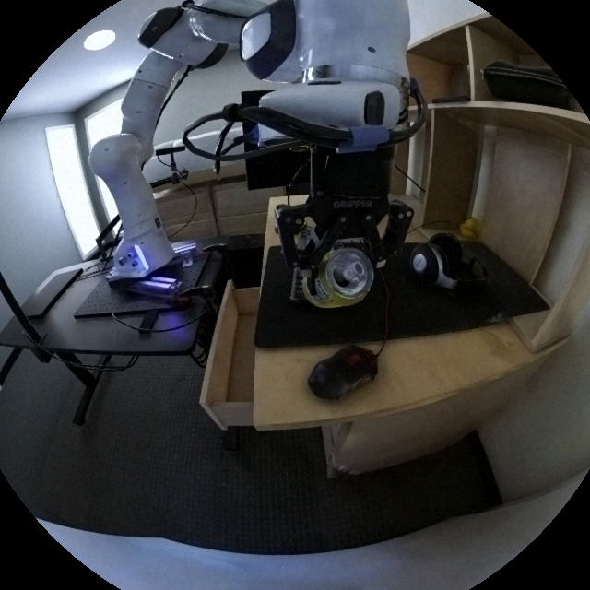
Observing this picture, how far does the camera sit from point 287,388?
341 mm

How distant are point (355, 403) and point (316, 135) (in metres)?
0.330

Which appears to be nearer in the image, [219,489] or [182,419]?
[219,489]

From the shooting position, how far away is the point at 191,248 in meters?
0.711

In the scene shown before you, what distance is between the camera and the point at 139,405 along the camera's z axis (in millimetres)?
1042

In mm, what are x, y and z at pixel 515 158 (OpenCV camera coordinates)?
(699, -433, 418)

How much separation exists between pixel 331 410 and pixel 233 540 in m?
0.884

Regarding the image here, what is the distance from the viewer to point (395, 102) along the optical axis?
11.0 cm

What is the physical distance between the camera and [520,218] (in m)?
0.473

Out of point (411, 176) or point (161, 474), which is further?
point (411, 176)

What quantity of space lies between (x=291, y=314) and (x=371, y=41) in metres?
0.439

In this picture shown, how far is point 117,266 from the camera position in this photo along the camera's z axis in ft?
1.856

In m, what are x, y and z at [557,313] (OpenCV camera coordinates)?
(0.506, 0.036, 0.249)

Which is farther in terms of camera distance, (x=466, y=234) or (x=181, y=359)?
(x=181, y=359)

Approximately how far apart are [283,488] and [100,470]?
0.974m

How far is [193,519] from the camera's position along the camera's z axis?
0.597 metres

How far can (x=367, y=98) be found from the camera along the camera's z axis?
8.8 centimetres

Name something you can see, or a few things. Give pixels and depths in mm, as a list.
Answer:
- black headphones [436,253]: 448 mm
- yellow drink can [345,284]: 271 mm
